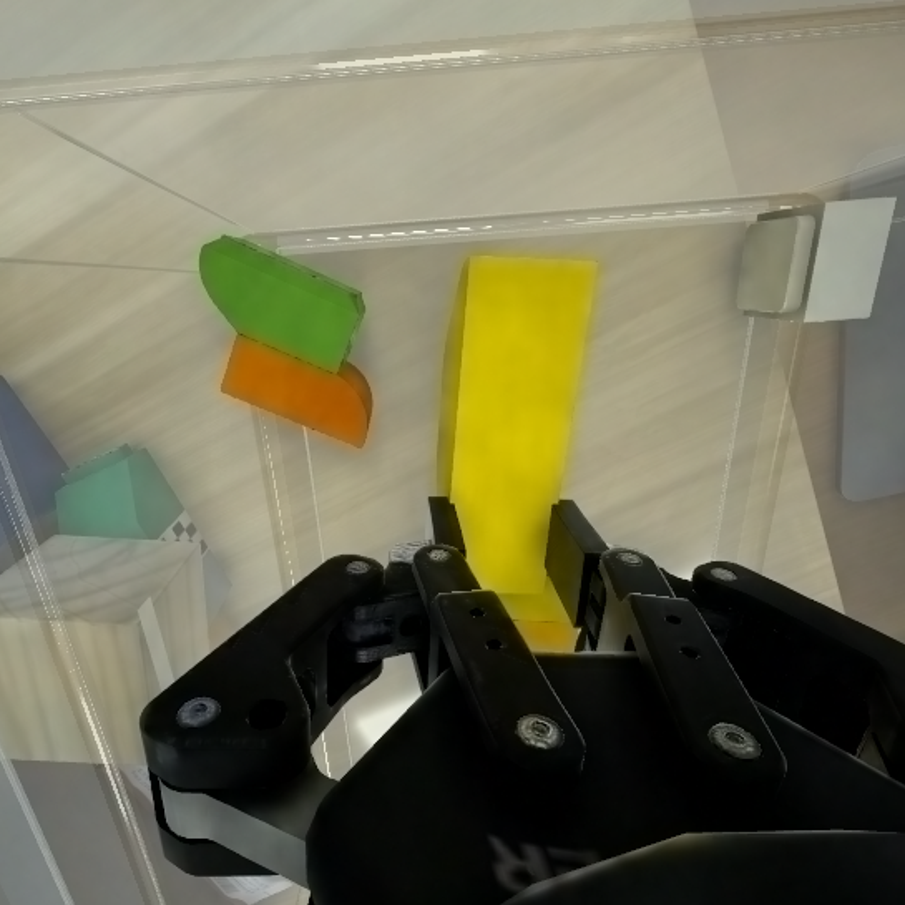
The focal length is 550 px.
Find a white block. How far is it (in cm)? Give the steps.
Location: (844, 244)
Opposite edges: (816, 204), (816, 322)
Span in pixels = 322 - 204 = 118 px
Real span ~ 3.2 cm
Depth = focal length * real span / span in pixels = 550 * 3.2 / 118 = 14.9 cm
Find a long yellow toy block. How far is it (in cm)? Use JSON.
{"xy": [502, 344], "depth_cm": 14.2}
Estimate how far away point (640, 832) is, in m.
0.065
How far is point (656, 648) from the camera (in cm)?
8.8
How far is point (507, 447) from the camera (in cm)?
15.4
